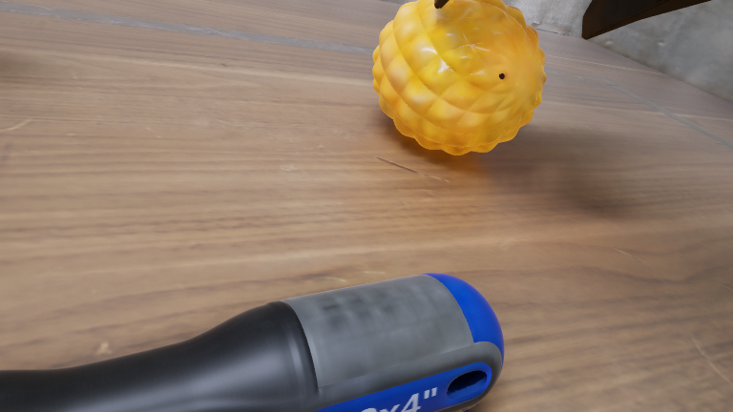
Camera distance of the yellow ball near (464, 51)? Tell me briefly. Roughly 21.1 centimetres.
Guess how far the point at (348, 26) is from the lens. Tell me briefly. 47.9 centimetres, roughly.
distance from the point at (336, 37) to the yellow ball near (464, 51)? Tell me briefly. The distance is about 24.2 centimetres.
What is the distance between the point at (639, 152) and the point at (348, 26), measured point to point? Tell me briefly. Looks like 28.9 centimetres.
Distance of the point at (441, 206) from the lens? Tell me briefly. 21.5 centimetres or so.
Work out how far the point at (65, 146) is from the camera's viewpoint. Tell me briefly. Depth: 18.4 centimetres.
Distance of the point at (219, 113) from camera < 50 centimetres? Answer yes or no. yes
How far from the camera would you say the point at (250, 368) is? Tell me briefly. 8.6 centimetres from the camera.
